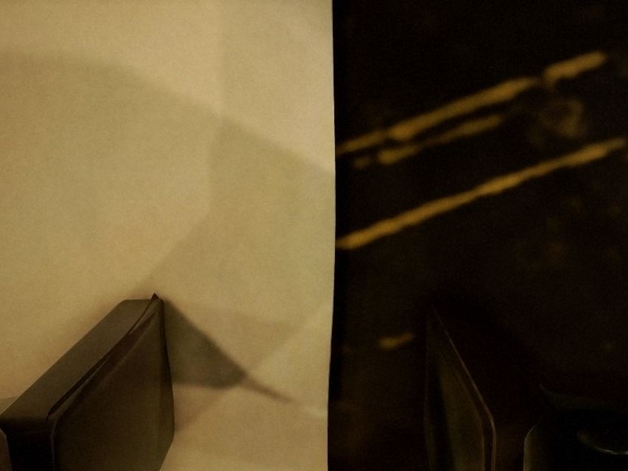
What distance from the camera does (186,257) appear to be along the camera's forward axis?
91 millimetres

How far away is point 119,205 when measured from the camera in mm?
90

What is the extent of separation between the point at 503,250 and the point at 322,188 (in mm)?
28

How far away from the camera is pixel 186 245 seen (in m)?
0.09

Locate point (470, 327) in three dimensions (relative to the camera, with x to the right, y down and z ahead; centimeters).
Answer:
(1.9, 1.1, 8.1)

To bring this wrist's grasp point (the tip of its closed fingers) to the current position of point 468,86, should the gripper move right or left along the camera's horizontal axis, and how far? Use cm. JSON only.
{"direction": "right", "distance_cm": 2.3}

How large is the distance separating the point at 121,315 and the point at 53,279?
1.5cm

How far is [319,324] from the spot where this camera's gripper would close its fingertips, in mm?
9

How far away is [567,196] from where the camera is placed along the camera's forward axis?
0.304ft

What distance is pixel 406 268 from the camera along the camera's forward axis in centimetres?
9.5

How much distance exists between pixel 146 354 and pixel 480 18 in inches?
2.42

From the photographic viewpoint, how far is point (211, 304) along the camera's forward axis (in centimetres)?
9.2

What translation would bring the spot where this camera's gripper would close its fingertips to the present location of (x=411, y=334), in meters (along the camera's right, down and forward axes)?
(0.017, -0.004, 0.001)

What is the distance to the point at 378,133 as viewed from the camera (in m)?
0.09

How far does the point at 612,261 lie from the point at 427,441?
0.122 ft

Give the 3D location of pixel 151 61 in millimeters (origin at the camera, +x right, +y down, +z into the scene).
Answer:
(-21, -22, 86)

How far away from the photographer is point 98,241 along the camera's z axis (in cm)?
9.2

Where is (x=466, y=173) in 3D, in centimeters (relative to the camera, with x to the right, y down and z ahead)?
(2.1, -0.9, 9.2)

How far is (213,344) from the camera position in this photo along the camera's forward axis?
93mm

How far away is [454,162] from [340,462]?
0.160 feet

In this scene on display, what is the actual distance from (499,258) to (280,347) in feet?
0.11
